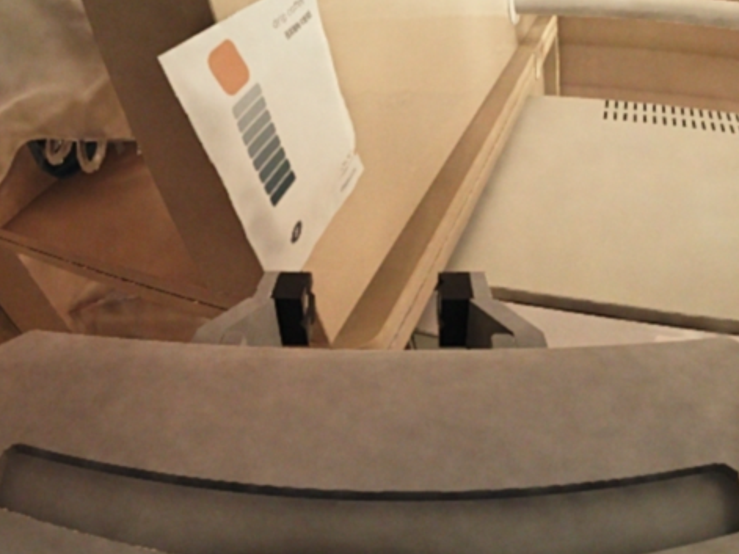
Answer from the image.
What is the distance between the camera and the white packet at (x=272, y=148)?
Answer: 20.8 centimetres
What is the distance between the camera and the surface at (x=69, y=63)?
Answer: 39.6 centimetres
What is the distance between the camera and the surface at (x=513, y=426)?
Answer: 9.1 centimetres
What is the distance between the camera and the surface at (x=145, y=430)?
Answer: 9.3 centimetres
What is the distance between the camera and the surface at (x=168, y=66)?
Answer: 15.7 centimetres
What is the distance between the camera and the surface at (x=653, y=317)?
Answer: 31.1 centimetres
